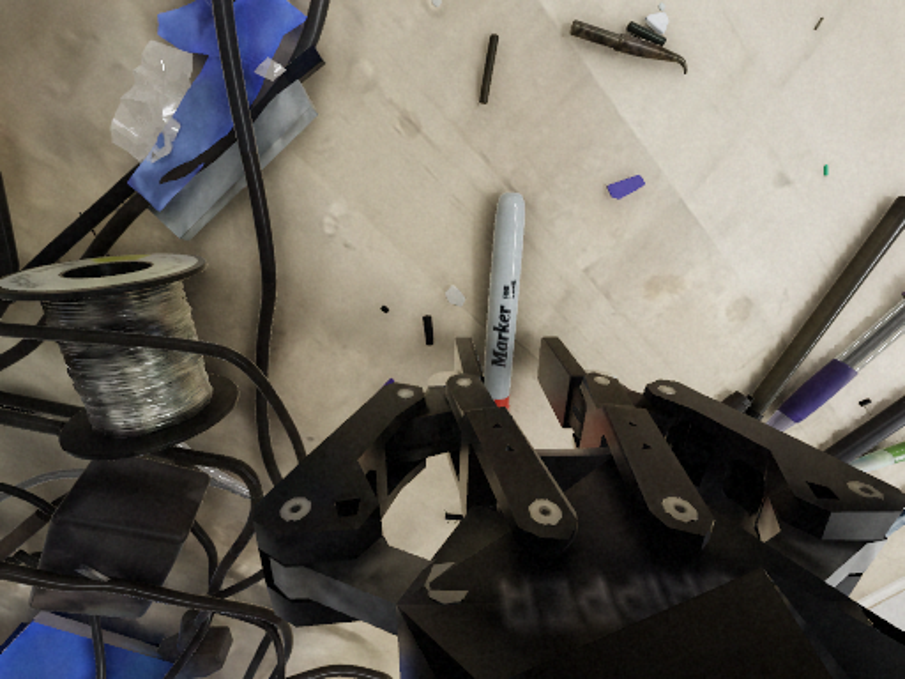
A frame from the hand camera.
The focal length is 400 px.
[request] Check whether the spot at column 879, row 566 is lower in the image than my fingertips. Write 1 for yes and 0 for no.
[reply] 1.
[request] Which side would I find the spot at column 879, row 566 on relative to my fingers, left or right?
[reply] The answer is right.
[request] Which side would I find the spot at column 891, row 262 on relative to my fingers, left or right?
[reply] The answer is right.
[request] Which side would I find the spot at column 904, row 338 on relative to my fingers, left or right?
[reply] The answer is right.
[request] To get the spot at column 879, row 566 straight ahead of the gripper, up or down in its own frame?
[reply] The gripper should go down.
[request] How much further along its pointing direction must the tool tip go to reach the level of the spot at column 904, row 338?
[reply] Roughly 9 millimeters.
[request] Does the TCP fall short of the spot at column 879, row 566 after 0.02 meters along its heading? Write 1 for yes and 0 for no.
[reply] 0
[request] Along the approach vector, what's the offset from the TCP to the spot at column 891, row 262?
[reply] Something like 9 millimeters.
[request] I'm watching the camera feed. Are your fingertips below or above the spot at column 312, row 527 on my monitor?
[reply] In the picture, the fingertips are above the spot at column 312, row 527.
